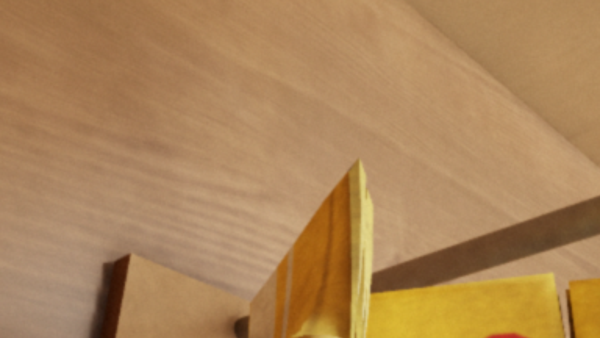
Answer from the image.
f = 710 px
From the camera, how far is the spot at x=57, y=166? Around 30.1 centimetres.
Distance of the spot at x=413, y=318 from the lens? Around 16.2 centimetres.
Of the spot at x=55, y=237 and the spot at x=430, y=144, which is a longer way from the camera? The spot at x=430, y=144.
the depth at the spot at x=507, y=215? Around 62.0 centimetres.
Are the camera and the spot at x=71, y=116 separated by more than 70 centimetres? Nope.
